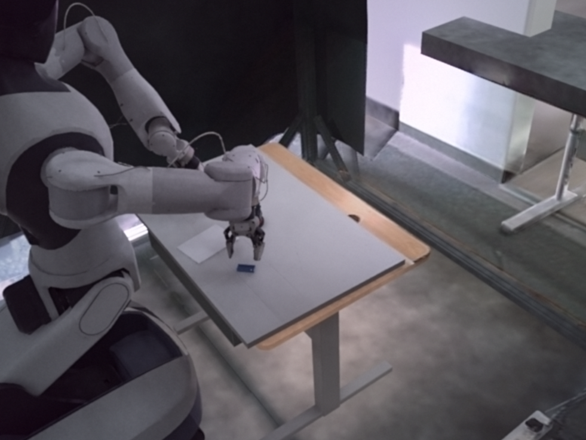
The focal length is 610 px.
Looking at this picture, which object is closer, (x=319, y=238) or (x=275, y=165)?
(x=319, y=238)

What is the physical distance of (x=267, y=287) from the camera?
1.600 meters

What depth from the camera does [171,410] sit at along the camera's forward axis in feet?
5.366

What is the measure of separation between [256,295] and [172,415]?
405 millimetres

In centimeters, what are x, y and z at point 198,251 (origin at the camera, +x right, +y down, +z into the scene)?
(-26.7, 8.9, 173.1)

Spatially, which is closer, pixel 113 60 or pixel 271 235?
pixel 113 60

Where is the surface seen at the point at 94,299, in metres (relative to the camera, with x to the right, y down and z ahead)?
(-0.503, 0.202, 1.552)

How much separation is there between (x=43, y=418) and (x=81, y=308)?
0.329 m

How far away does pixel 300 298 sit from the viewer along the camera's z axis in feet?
5.125

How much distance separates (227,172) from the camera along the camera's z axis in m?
1.200

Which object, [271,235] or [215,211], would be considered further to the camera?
[271,235]

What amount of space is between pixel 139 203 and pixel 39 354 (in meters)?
0.605

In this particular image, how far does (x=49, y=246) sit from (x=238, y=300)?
0.473m

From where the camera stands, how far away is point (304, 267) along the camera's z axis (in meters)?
1.655

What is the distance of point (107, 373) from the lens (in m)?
1.830

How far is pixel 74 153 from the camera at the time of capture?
1.157 m

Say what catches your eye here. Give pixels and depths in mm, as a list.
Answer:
- white power strip (526, 437): 1835 mm
- white paper sheet (209, 247): 1741 mm

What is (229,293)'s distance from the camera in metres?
1.590
